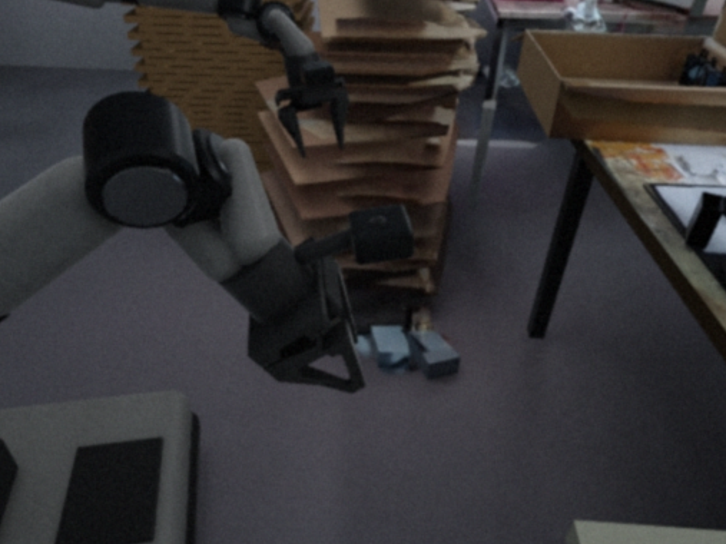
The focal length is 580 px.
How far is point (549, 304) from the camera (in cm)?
151.1
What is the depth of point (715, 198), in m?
0.68
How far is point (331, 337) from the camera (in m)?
0.42
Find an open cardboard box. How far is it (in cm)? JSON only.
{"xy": [562, 96], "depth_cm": 88.8}
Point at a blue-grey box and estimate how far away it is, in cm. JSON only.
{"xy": [393, 354], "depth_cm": 145.9}
